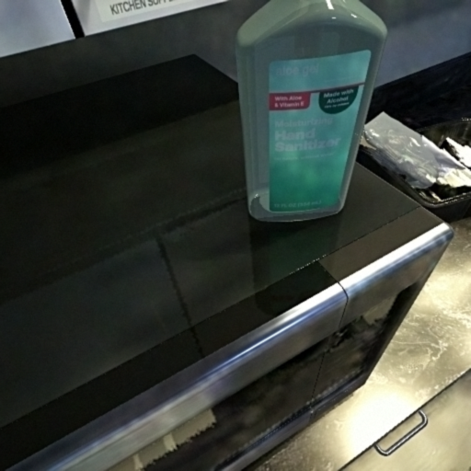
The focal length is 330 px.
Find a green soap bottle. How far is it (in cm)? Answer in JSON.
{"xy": [326, 74], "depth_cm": 16.2}
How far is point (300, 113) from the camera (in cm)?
17.8
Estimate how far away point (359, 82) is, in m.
0.168
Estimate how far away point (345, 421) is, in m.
0.455
